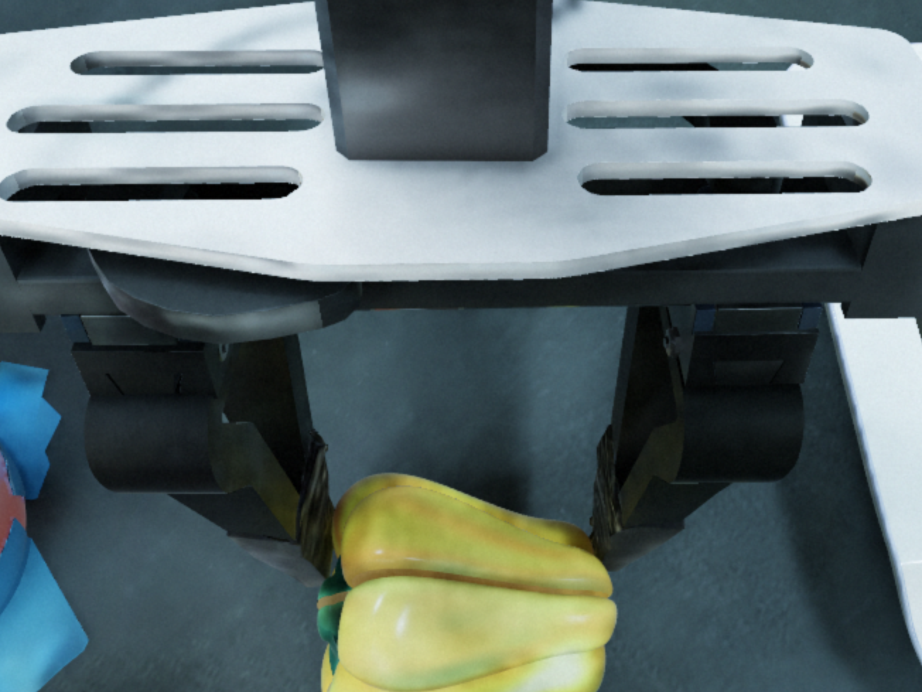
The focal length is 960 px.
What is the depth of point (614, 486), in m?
0.20
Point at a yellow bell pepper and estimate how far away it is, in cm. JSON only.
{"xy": [385, 675], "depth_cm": 17.2}
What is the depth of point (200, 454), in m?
0.15
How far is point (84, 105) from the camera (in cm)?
14.0
